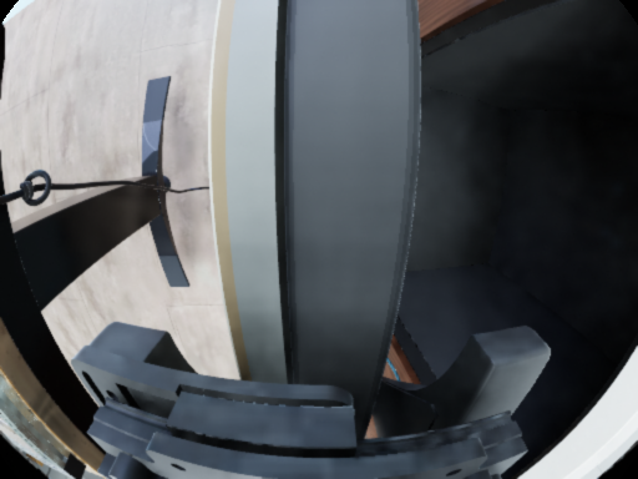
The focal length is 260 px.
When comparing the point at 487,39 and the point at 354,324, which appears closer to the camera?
the point at 354,324

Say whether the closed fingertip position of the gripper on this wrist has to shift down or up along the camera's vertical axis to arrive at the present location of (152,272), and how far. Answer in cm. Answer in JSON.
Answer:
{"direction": "down", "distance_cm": 3.8}

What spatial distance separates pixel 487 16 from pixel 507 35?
0.055 m

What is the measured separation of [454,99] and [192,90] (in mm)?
813

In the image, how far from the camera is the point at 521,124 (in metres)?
0.664

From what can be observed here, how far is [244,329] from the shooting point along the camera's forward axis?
7.2 centimetres

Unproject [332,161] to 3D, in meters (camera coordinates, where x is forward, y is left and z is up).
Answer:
(0.053, -0.003, 0.016)

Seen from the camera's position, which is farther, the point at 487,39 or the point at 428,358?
the point at 428,358

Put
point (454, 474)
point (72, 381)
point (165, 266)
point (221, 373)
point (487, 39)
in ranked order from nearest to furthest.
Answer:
1. point (454, 474)
2. point (72, 381)
3. point (487, 39)
4. point (165, 266)
5. point (221, 373)

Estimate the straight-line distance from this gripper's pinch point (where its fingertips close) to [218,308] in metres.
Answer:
0.897

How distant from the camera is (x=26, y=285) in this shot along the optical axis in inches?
6.39

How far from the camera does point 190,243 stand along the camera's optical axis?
2.736ft

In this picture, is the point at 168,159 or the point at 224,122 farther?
the point at 168,159

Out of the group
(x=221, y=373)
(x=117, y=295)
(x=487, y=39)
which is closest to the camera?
(x=487, y=39)

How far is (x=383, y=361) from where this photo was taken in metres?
0.069

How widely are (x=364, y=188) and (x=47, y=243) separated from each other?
1.285ft

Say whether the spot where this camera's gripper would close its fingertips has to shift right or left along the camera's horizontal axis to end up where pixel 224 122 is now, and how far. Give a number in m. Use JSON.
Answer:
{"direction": "left", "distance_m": 0.022}

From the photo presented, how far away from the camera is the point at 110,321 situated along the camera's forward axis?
2.931ft

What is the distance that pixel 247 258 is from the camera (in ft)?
0.208

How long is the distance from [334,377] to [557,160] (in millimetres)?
899

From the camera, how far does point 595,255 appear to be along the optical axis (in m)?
0.434

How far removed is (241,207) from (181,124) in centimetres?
83.4

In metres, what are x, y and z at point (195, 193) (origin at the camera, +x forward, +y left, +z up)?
(0.779, 0.398, 0.146)

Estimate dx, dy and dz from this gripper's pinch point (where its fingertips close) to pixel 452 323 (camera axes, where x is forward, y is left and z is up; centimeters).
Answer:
(44.3, -33.8, -12.8)

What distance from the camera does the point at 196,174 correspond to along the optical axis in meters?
0.758

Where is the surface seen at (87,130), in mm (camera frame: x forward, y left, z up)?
(626, 818, 386)

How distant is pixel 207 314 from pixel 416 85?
105.5 cm
